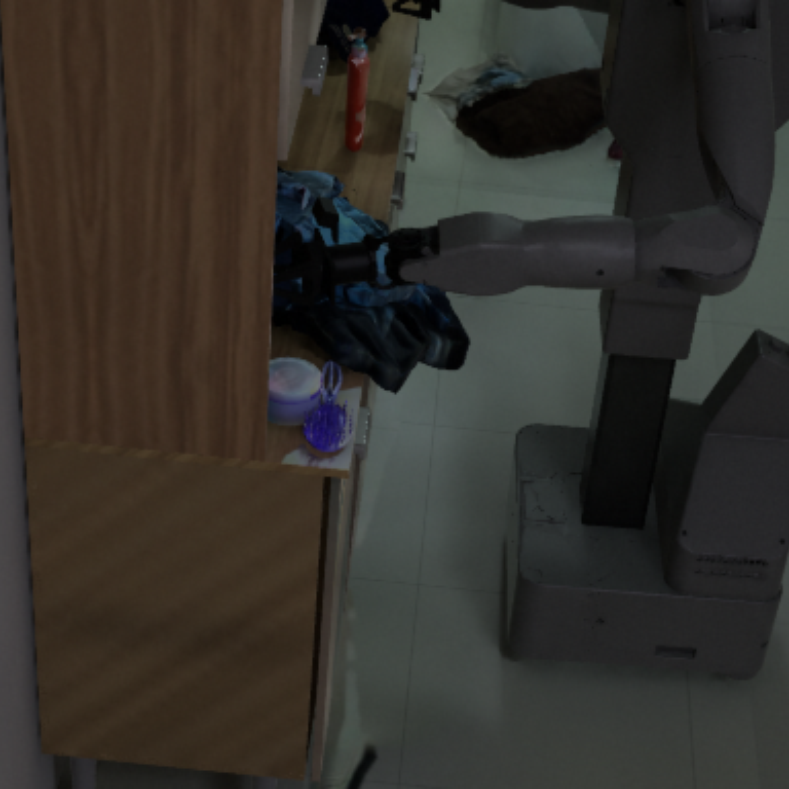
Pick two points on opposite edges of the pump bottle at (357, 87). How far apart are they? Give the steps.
True size ≈ 23.4 cm
Edge pixels: (355, 151), (359, 26)
Size in the image = sqrt((359 - 355)^2 + (151 - 26)^2) = 125 px
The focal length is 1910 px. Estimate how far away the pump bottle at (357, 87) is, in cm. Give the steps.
Depth = focal length * true size / size in the image = 1910 * 23.4 / 125 = 357.6 cm
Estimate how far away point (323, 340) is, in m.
2.943
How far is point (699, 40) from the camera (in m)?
2.805
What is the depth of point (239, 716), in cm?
307.9
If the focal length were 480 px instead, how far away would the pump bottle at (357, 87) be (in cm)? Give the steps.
Depth = focal length * true size / size in the image = 480 * 23.4 / 125 = 89.9 cm
